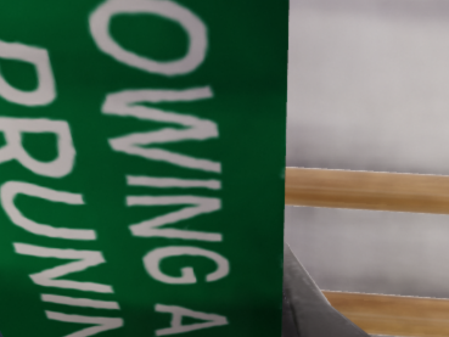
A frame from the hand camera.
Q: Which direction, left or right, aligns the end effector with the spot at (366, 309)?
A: right
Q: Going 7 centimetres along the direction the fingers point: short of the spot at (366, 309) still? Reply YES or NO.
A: NO
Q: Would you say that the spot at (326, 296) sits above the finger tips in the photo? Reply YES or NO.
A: NO
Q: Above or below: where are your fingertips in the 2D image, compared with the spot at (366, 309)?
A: above
